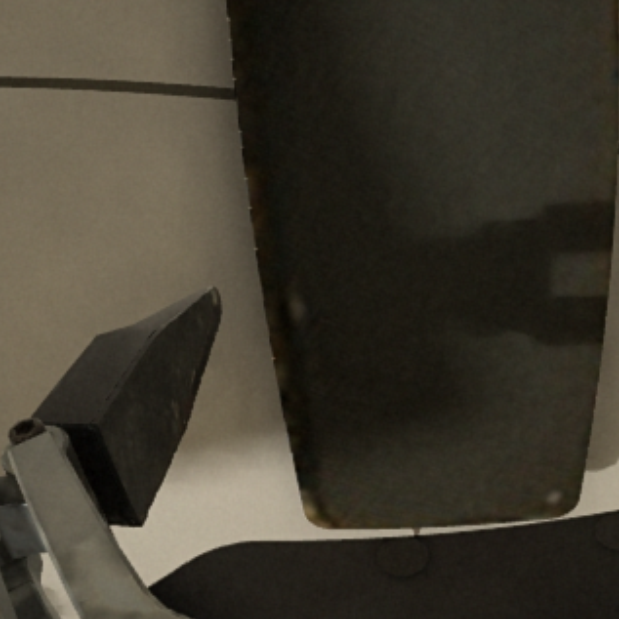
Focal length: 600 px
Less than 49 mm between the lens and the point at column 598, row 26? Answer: no
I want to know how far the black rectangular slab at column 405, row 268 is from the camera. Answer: about 137 mm
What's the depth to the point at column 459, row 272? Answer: about 136 mm
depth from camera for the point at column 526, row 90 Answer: about 115 mm
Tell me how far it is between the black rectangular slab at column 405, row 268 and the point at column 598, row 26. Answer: about 71 mm
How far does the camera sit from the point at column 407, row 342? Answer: about 146 mm
